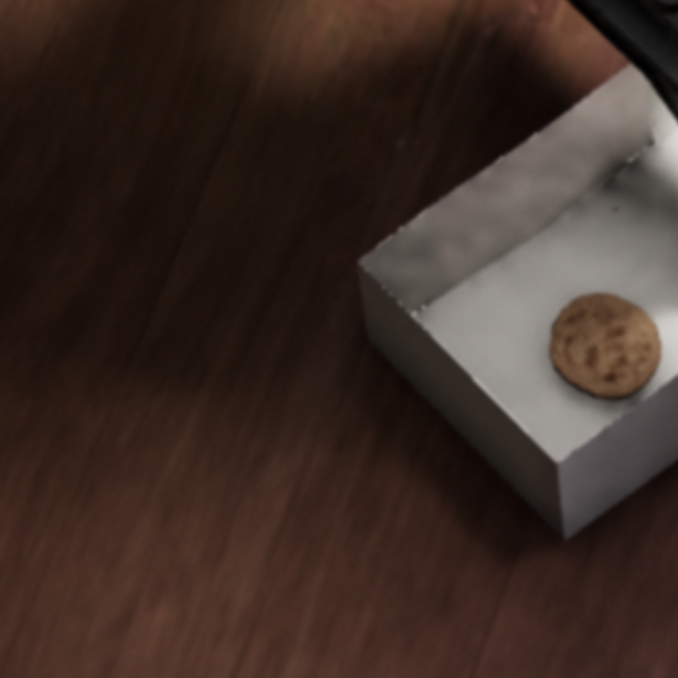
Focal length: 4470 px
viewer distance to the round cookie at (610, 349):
1.44 meters
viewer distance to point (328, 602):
1.42 meters
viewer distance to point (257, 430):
1.45 meters
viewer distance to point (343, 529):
1.43 meters
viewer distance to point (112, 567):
1.43 meters
